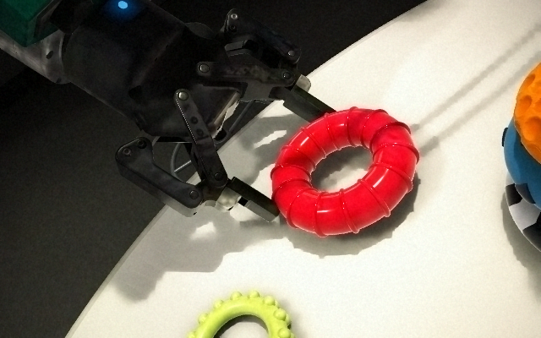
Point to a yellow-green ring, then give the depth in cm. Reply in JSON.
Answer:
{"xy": [271, 313], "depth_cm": 26.6}

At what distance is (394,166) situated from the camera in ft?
0.88

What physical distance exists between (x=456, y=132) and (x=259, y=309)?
16.6 centimetres

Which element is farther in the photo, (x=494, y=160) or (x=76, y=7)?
(x=494, y=160)

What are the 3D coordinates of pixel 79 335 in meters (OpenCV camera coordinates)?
(-0.135, 0.117, 0.340)

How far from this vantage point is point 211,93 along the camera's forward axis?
318mm

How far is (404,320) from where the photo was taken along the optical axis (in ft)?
0.79

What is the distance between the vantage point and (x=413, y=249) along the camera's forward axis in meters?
0.27

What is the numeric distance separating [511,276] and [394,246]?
2.44 inches

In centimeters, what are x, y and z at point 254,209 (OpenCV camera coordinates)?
(-1.1, 2.7, 31.4)

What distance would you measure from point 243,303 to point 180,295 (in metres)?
0.06

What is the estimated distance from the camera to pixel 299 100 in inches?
13.16

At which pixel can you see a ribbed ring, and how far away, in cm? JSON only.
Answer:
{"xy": [295, 201], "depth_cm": 28.6}

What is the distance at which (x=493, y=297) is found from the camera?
0.756ft

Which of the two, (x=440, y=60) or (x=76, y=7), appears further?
(x=440, y=60)

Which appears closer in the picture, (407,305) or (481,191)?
(407,305)

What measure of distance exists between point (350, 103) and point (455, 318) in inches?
7.49

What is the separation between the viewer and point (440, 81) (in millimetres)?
345

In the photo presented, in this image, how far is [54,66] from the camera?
0.31 metres
